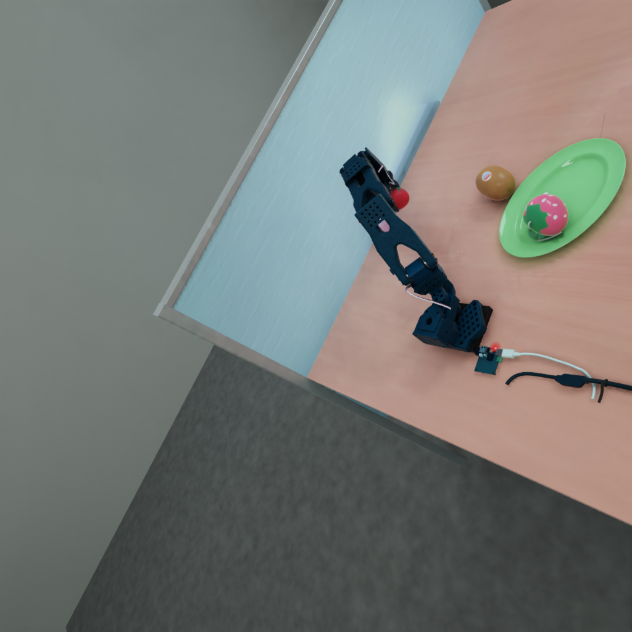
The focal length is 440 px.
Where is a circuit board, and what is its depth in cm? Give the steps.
Position in the image: (488, 353)
Edges: (494, 375), (499, 343)
Apparent span = sqrt((499 - 494)^2 + (375 - 343)^2) = 32 px
Actual span: about 5.0 cm
Depth = focal length * actual span / apparent span = 440 * 5.0 / 32 = 68.8 cm
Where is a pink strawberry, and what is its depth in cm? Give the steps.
Position in the image: (546, 220)
Edges: (539, 195), (553, 240)
Apparent span = sqrt((553 - 539)^2 + (240 - 195)^2) = 47 px
Actual span: about 7.4 cm
Depth = focal length * actual span / apparent span = 440 * 7.4 / 47 = 69.3 cm
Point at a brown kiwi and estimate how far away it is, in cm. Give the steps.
Position in the image: (500, 186)
Edges: (477, 173), (513, 191)
Apparent span = sqrt((513 - 477)^2 + (191 - 173)^2) = 40 px
Actual span: about 7.2 cm
Depth = focal length * actual span / apparent span = 440 * 7.2 / 40 = 79.2 cm
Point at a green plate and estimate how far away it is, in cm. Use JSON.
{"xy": [595, 178], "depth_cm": 69.8}
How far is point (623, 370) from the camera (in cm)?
55.5
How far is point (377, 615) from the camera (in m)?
1.394
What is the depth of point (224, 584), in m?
1.907
